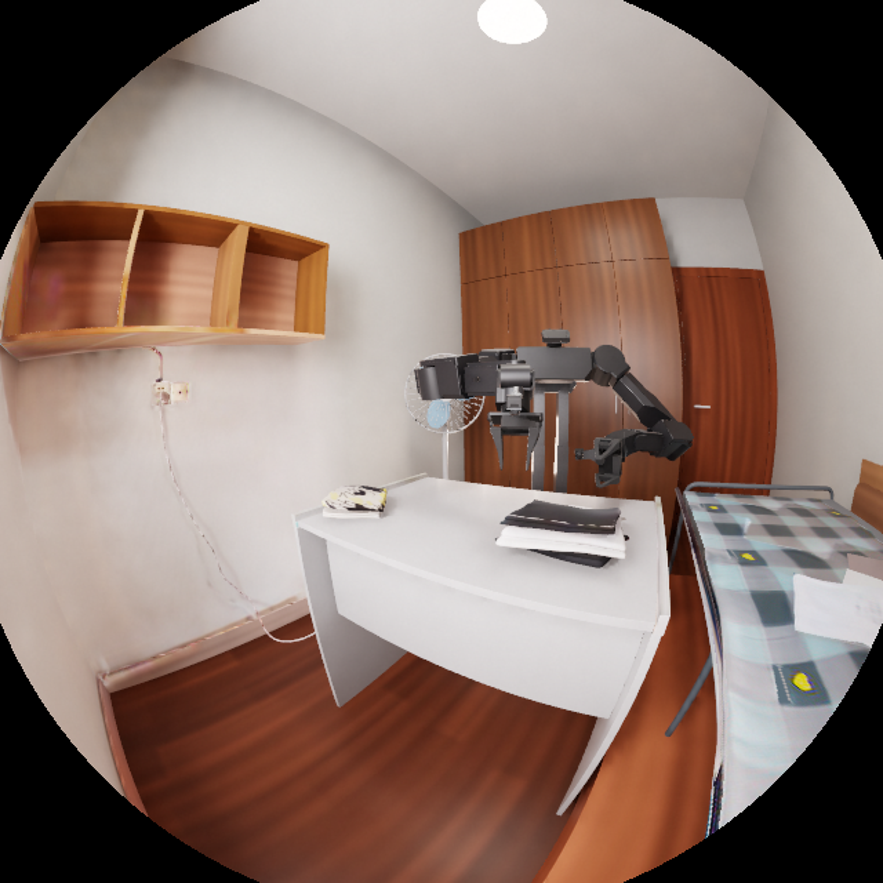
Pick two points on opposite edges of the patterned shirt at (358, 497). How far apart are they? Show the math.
Actual size ≈ 15.8 cm
Endpoints: (325, 496), (386, 499)
Size in the image = sqrt((386 - 325)^2 + (499 - 496)^2) = 61 px
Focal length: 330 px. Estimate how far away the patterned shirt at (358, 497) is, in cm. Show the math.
Distance from the camera = focal length * actual size / size in the image = 330 * 15.8 / 61 = 85.5 cm
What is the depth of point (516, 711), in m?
0.833
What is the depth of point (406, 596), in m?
0.690
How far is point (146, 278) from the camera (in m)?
0.728
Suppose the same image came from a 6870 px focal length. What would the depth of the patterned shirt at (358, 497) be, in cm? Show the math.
Distance from the camera = focal length * actual size / size in the image = 6870 * 15.8 / 61 = 1779.4 cm
